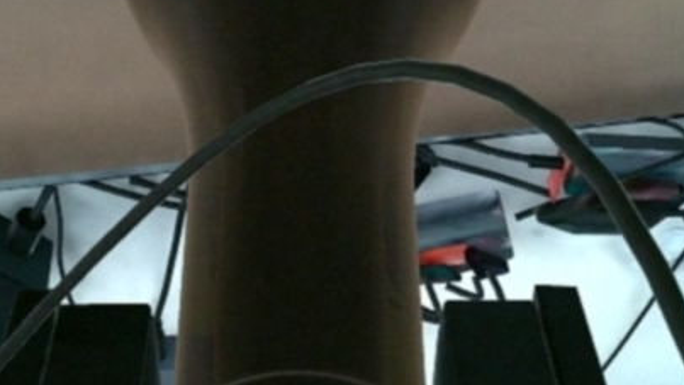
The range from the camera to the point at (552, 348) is thirteen centimetres.
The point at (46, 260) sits eighty-five centimetres from the camera.
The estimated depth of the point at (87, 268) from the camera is seven centimetres.
